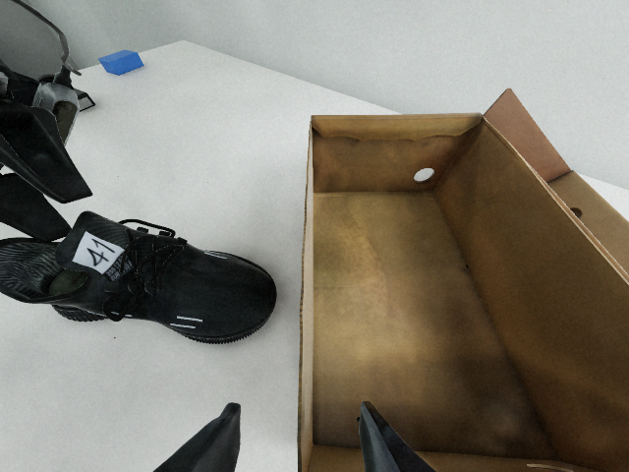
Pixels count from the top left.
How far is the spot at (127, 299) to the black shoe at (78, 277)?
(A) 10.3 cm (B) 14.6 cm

A

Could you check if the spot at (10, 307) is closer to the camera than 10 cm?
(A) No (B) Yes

A

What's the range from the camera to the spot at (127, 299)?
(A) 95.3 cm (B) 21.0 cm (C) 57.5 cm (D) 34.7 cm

B

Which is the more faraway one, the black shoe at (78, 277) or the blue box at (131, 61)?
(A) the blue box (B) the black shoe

A

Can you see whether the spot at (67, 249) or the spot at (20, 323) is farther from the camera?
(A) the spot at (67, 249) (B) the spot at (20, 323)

B

